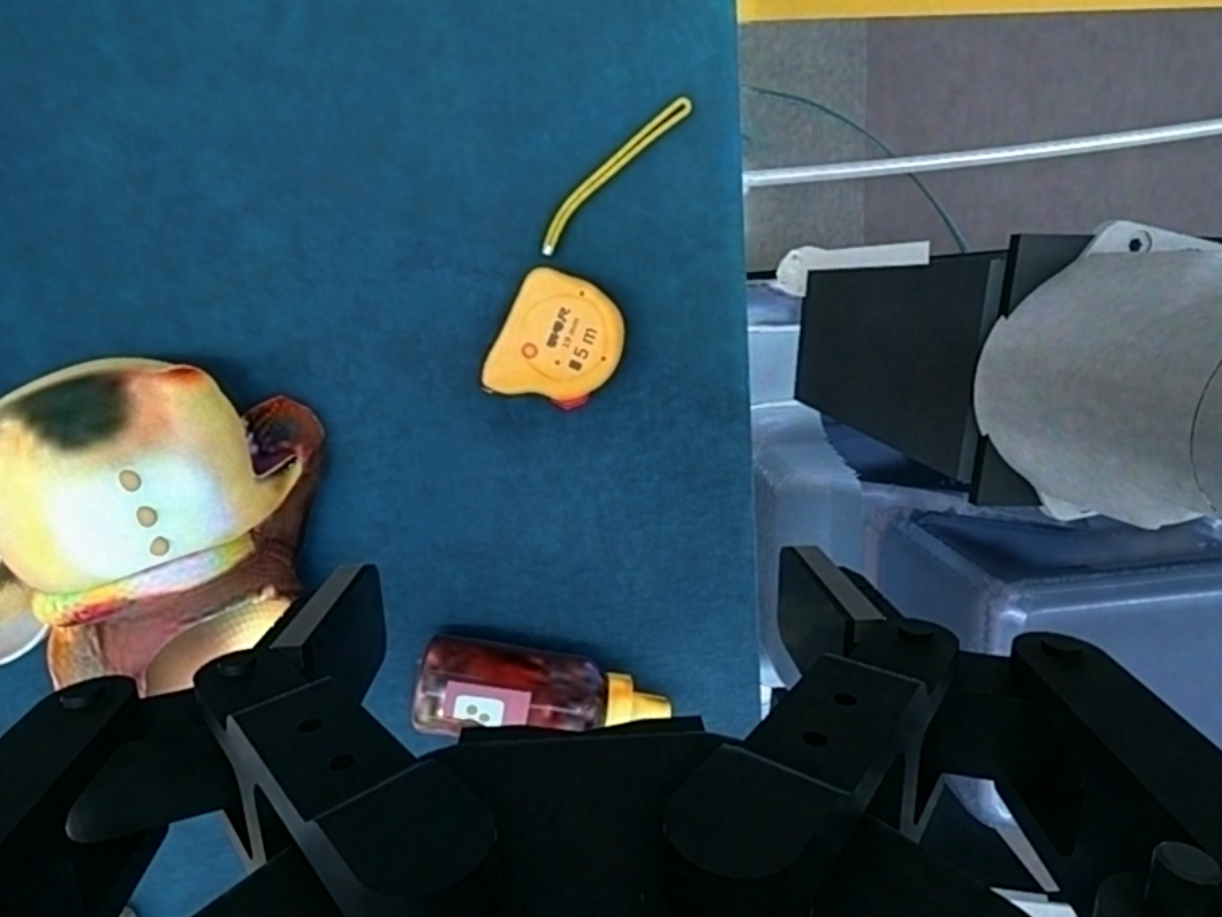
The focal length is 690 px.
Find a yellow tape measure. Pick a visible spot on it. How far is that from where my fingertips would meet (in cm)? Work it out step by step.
Where the fingertips would meet: pixel (581, 586), depth ≈ 15.5 cm
Yellow tape measure: pixel (537, 338), depth ≈ 38.6 cm
Ahead = object depth − fingertip depth = 38.6 − 15.5 = 23.1 cm
Right of the fingertips ≈ -3.0 cm
Down from the fingertips ≈ -10.0 cm
Straight-line distance = √(ahead² + right² + down²) = √(23.1² + (-3.0)² + (-10.0)²) = 25.3 cm
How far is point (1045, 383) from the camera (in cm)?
39.2
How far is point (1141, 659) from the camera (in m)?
0.469
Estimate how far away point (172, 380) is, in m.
0.347
